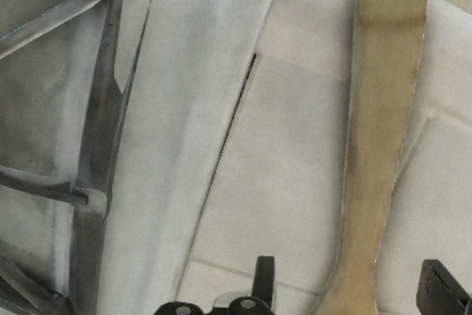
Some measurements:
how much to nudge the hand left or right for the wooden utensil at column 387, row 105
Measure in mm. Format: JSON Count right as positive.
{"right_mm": 15}
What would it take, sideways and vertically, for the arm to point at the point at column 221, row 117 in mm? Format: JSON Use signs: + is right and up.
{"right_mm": -52, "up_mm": 63}
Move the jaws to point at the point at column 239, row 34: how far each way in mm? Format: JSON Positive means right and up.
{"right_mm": -43, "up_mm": 96}
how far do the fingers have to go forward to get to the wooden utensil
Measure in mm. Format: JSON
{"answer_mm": 8}
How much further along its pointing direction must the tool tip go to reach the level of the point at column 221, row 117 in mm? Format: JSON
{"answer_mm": 17}
